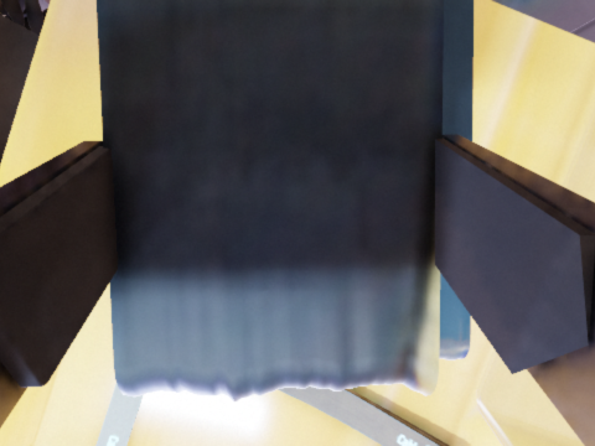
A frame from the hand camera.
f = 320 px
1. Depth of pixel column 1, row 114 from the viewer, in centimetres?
42.0 centimetres
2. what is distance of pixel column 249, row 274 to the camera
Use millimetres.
68 millimetres
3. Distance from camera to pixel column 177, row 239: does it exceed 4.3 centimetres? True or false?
true
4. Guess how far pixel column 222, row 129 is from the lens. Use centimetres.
6.6 centimetres
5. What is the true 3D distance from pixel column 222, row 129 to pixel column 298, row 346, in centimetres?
5.0 centimetres
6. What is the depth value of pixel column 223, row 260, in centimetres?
6.7 centimetres
